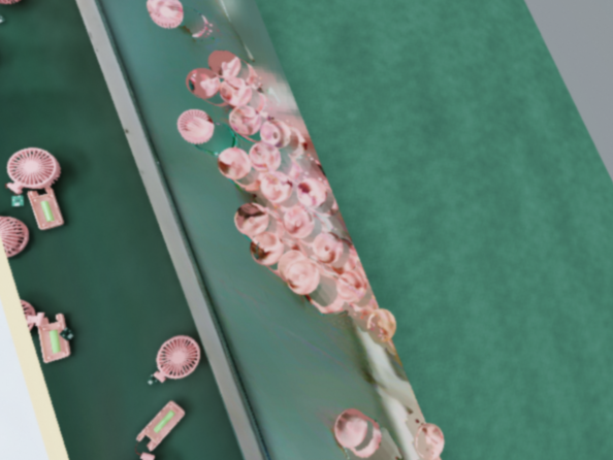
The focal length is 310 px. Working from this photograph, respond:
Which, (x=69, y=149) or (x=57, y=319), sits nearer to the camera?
(x=57, y=319)

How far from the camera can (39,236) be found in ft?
2.393

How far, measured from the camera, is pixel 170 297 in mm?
780

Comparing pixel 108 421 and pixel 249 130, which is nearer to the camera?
pixel 108 421

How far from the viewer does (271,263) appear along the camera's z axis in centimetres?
83.9

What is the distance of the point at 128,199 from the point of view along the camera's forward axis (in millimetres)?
790

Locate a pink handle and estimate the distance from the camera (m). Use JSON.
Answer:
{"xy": [43, 204], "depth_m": 0.728}

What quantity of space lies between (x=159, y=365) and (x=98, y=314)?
19.1 centimetres

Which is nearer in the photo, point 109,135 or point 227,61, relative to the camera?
point 109,135

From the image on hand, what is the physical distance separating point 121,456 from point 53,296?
15.33 inches

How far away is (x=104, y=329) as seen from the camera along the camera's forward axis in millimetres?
733

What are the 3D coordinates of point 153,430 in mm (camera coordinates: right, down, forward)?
(-351, 456, 720)

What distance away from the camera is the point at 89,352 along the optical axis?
71.9 centimetres

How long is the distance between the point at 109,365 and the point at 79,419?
0.117 metres

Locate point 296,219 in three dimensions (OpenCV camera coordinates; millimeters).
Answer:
(-31, -33, 893)

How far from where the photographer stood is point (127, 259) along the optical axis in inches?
30.25

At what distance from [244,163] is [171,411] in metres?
0.641

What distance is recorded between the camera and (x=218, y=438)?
0.758 m
